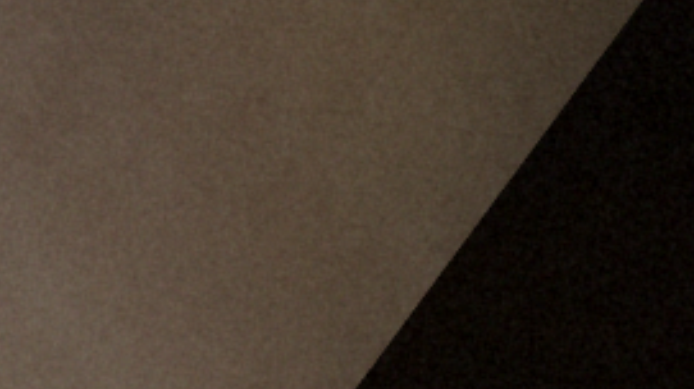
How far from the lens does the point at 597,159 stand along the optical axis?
0.494 metres

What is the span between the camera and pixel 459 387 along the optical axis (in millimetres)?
393

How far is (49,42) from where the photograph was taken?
0.248m

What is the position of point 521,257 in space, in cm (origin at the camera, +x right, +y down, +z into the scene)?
(4.1, 1.5, 44.5)

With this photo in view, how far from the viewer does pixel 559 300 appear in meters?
0.426

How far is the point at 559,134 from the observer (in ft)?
1.670

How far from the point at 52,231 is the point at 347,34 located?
0.366 ft

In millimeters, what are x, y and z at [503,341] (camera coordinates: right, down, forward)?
(34, 32, 410)

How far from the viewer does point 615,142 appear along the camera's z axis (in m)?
0.504

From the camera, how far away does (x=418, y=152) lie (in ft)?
1.337

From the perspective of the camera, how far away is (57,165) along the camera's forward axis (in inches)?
10.04

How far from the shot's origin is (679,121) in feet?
1.693

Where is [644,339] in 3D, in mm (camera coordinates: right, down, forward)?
(65, 32, 411)
